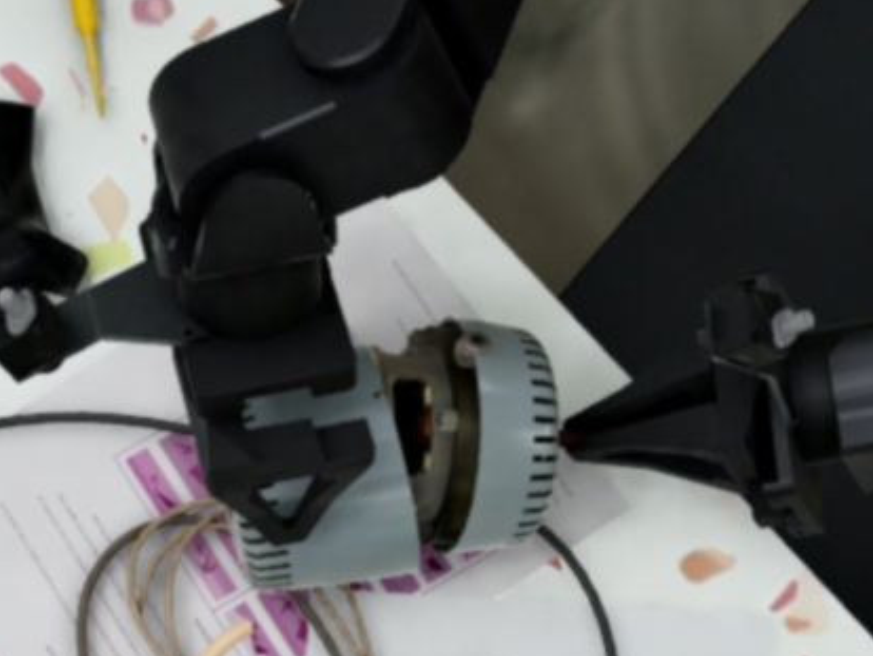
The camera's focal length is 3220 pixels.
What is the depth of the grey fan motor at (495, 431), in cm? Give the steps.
True span ≈ 9.6 cm
Edge pixels: (461, 318), (527, 537)
Span in the image = sqrt((527 - 461)^2 + (537 - 318)^2) = 229 px
Distance from the camera = focal length * true span / span in the image = 3220 * 9.6 / 229 = 135.0 cm
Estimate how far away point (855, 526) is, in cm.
195.1
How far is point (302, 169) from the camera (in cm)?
118.6
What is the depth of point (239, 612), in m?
1.404
